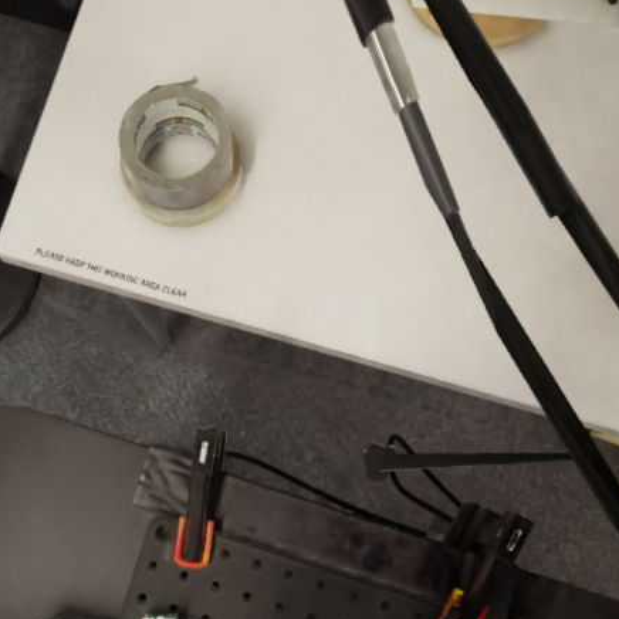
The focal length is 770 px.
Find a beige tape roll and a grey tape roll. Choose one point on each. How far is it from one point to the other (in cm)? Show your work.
Beige tape roll: at (232, 186), depth ~ 72.5 cm
Grey tape roll: at (200, 189), depth ~ 68.4 cm
Gap in the image plane ~ 3.0 cm
Depth gap = 72.5 - 68.4 = 4.1 cm
Distance = sqrt(gap in the image plane**2 + depth gap**2) = sqrt(3.0**2 + 4.1**2) = 5.1 cm
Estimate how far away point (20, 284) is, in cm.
146.6
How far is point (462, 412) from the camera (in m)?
1.439
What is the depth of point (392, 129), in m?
0.759
